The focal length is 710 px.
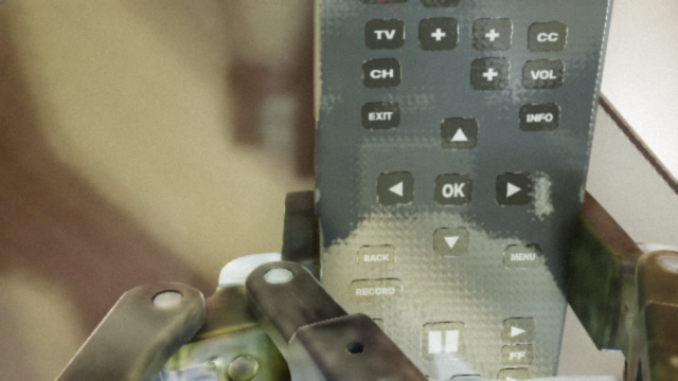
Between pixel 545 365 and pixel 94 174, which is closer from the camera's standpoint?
pixel 545 365

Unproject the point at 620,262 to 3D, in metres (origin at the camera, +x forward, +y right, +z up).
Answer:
(0.133, 0.052, -0.014)

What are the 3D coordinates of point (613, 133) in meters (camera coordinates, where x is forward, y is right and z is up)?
(0.195, 0.075, 0.015)

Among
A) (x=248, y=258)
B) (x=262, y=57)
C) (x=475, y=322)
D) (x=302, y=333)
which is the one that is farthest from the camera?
(x=262, y=57)

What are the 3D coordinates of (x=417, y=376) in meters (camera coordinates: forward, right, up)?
(0.090, 0.010, -0.023)

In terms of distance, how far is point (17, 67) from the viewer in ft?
0.598

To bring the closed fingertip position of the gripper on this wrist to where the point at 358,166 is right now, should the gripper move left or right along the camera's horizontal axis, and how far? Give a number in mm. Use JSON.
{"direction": "left", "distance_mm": 18}

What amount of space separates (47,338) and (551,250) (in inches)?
5.81

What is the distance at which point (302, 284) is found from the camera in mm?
119

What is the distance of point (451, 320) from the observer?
0.159m

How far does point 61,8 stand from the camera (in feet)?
0.583

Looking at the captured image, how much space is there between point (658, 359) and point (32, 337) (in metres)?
0.178

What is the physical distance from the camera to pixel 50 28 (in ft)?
0.588

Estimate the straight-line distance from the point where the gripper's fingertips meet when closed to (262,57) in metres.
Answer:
0.060

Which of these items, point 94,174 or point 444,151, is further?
point 94,174

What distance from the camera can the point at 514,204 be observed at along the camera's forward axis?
0.149 meters

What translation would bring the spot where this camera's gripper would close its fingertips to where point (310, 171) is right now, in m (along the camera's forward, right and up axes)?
(0.022, -0.030, 0.012)

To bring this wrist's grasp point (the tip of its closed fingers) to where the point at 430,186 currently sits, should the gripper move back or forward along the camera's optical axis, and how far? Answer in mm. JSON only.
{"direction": "back", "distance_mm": 27}

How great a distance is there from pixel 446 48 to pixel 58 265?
13.0cm

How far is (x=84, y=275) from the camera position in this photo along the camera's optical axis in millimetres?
205

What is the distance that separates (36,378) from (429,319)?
0.129 m

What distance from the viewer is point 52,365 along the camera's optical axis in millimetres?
215

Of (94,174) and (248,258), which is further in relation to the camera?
(94,174)

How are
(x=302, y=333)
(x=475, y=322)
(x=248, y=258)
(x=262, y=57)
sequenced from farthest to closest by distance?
(x=262, y=57) → (x=475, y=322) → (x=248, y=258) → (x=302, y=333)

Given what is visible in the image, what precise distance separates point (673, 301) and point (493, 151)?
0.149 ft

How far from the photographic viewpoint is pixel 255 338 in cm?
11.9

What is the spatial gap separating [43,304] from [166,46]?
0.280 feet
